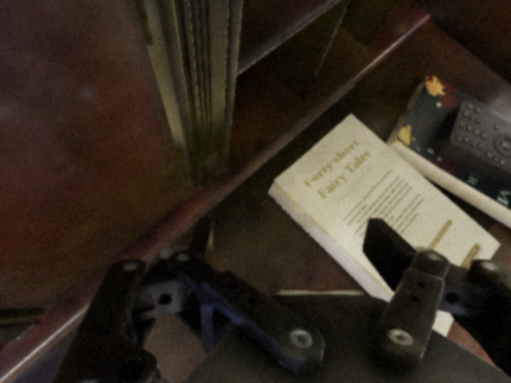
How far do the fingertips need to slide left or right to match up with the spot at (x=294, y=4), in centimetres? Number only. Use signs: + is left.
-1.1

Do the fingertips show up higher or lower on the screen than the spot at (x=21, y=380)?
higher

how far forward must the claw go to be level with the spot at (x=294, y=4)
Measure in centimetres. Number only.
7.9

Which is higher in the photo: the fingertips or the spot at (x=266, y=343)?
the fingertips

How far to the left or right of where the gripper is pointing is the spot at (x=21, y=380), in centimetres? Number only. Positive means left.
20.5

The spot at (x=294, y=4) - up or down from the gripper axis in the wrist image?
up

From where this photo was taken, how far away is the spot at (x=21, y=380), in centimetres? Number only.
23.0

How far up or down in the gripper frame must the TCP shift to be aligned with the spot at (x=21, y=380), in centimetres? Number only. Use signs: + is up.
-14.0

